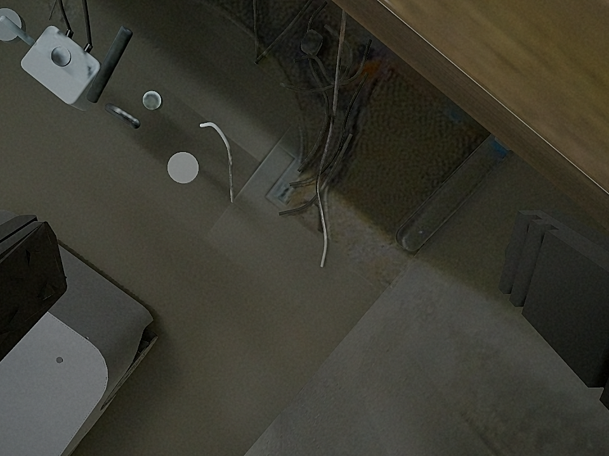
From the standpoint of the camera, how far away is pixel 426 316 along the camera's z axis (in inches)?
30.58

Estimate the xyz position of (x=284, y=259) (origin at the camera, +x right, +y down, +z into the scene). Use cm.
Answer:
(-5.6, 8.6, 102.3)

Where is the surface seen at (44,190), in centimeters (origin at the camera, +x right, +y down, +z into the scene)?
(-69.1, -9.8, 98.0)

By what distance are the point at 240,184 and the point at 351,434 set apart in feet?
2.075

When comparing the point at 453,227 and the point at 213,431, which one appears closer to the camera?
the point at 453,227

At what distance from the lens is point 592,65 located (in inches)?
5.95

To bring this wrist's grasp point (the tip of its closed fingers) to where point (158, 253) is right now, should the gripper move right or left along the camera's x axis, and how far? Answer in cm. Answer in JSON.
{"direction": "left", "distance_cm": 39.0}

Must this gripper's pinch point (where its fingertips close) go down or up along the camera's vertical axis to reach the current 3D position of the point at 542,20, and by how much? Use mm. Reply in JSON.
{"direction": "up", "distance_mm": 83}

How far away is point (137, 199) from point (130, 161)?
0.333ft

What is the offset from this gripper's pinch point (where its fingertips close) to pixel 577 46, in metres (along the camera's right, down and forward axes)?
(0.107, -0.074, 0.080)

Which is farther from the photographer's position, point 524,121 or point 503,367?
point 503,367

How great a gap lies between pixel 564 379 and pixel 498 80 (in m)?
0.434

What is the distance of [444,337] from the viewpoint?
0.682m

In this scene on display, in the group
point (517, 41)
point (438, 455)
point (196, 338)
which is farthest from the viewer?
point (196, 338)

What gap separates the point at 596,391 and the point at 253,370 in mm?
800

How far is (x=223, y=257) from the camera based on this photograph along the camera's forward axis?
1.014m

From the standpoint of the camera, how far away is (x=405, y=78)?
100.9 centimetres

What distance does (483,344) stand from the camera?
591 mm

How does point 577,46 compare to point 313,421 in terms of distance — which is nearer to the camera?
point 577,46

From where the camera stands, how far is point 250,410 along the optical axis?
3.424 feet

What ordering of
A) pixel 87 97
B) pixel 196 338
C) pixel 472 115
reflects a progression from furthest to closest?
1. pixel 196 338
2. pixel 87 97
3. pixel 472 115

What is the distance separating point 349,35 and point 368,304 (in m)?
0.711

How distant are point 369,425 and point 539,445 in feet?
1.051

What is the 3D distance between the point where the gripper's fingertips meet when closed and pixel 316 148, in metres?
0.949

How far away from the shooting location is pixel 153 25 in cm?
96.8

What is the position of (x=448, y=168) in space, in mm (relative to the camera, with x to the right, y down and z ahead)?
(378, -159, 1029)

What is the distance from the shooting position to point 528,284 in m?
0.067
